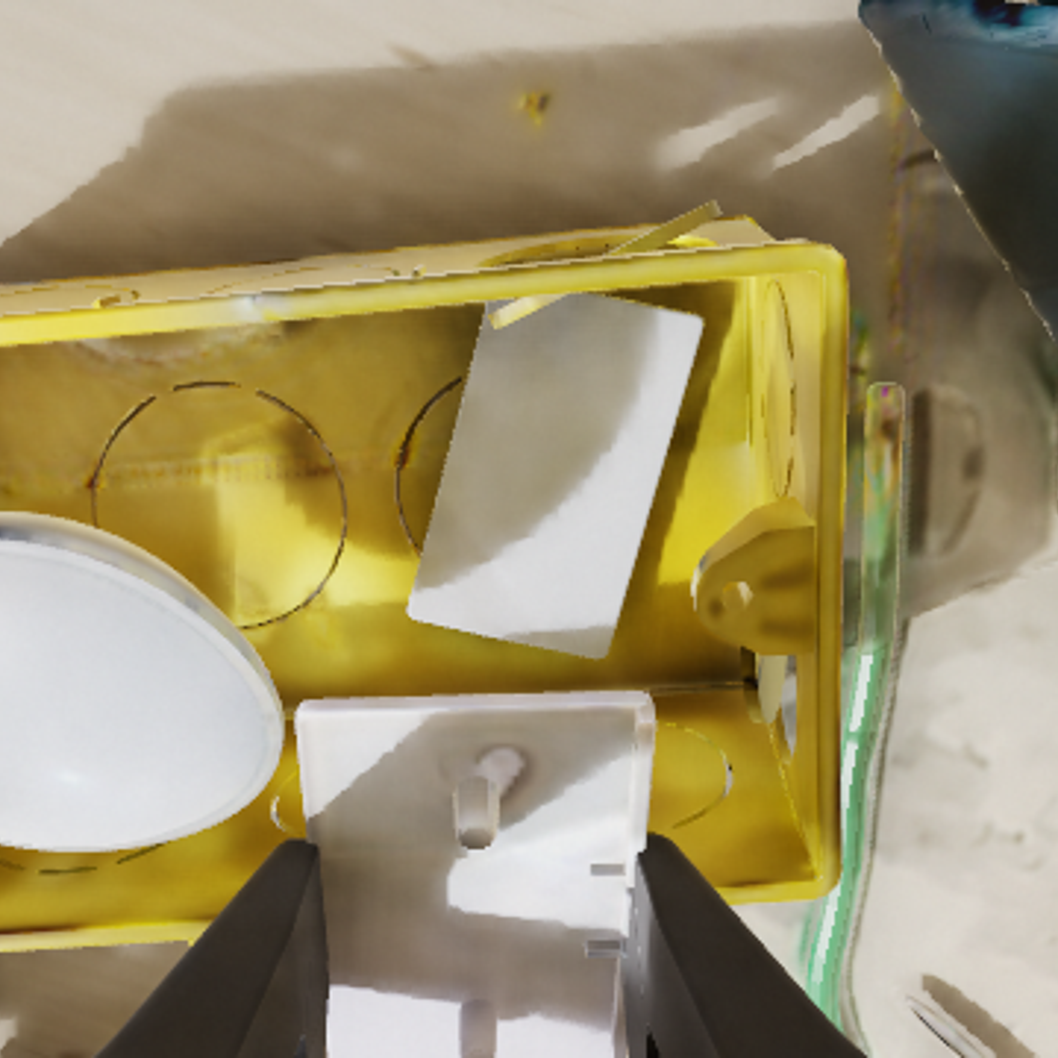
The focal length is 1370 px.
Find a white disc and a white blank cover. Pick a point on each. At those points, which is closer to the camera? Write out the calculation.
White disc: pixel (48, 700), depth ≈ 11.3 cm
White blank cover: pixel (571, 512), depth ≈ 16.2 cm
Depths: 11.3 < 16.2
Answer: white disc
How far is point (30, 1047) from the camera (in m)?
0.194
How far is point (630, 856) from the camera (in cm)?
10.2
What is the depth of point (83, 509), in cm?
16.9
